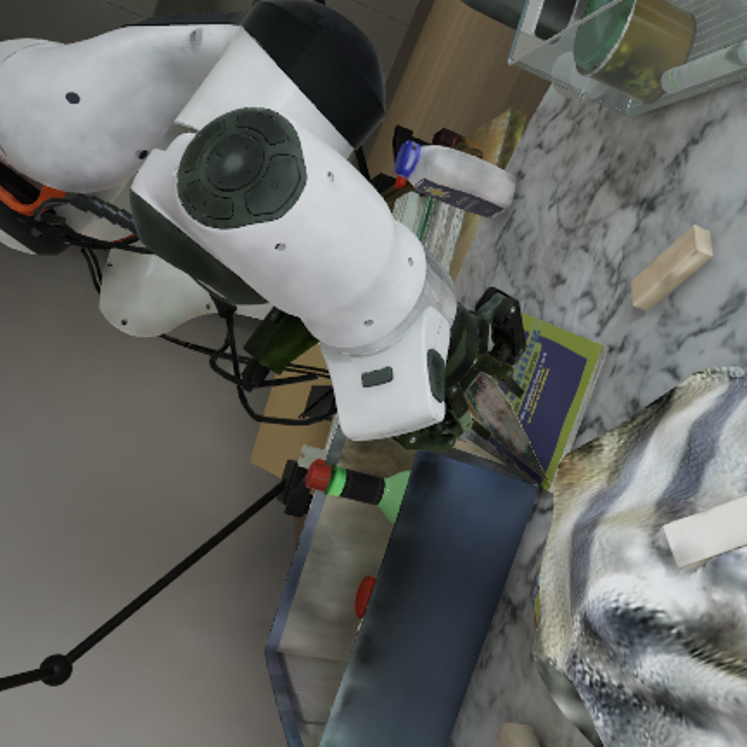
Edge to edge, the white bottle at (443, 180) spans 6.3 cm.
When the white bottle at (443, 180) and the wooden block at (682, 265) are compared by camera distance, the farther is the white bottle.
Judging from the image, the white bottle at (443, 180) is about 11.8 cm long.
